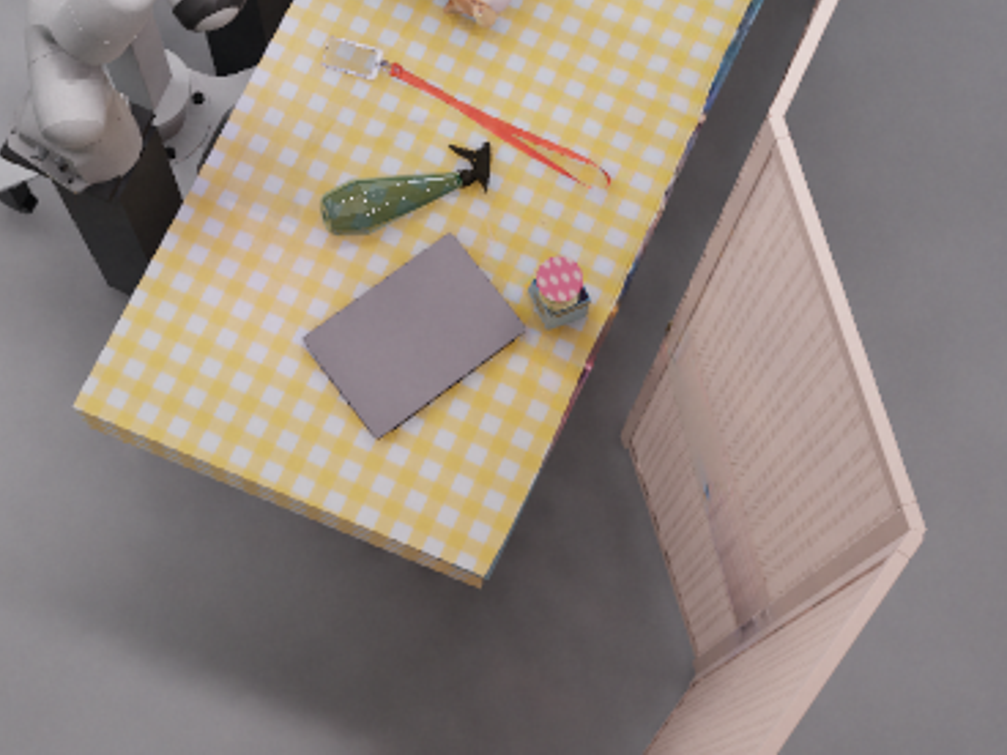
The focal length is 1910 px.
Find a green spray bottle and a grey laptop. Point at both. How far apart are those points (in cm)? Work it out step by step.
Green spray bottle: at (378, 198), depth ≈ 312.1 cm
Grey laptop: at (417, 359), depth ≈ 309.4 cm
Offset in the image plane ≈ 26.7 cm
Depth offset = 312.1 - 309.4 = 2.7 cm
Distance = √(offset in the image plane² + depth offset²) = √(26.7² + 2.7²) = 26.8 cm
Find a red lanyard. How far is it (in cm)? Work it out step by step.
Location: (335, 47)
Edges: (325, 45), (578, 161)
Span in the image = √((578 - 325)² + (161 - 45)²) = 278 px
Physical span ≈ 48.1 cm
Depth = focal length × physical span / span in the image = 1910 × 48.1 / 278 = 330.5 cm
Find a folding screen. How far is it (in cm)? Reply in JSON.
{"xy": [775, 376], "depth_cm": 248.4}
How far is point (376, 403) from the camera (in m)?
3.065
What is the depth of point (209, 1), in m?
2.650
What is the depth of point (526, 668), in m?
3.631
